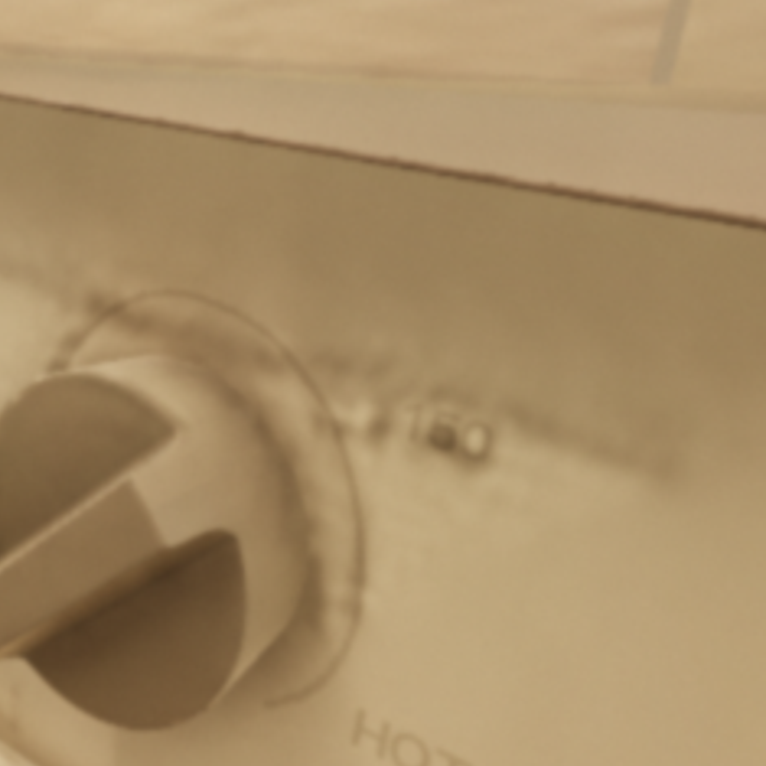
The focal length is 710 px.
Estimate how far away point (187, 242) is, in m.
0.08
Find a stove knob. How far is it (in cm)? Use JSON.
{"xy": [132, 510], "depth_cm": 5.9}
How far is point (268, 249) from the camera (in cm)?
7.6
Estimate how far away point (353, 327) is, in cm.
7.2
